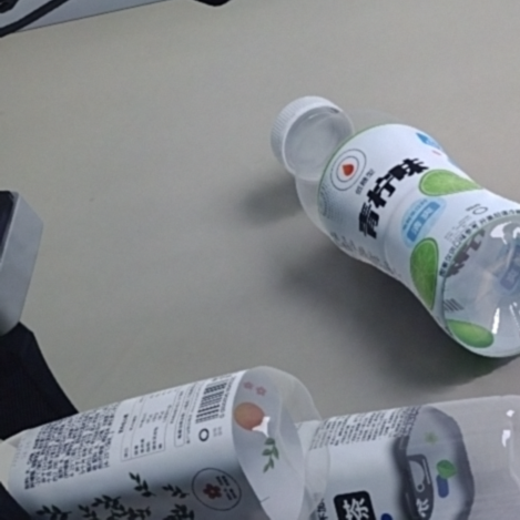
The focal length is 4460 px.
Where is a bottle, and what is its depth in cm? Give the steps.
Pixel: (510, 267)
Opposite edges: (388, 273), (461, 169)
Size in pixels = √((461 - 388)² + (273 - 169)²) = 127 px
Actual size ≈ 6.0 cm
Distance = focal length · actual size / size in pixels = 4460 · 6.0 / 127 = 210.7 cm
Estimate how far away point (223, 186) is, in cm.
227.5
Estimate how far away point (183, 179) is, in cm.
229.6
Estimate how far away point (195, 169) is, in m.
2.30
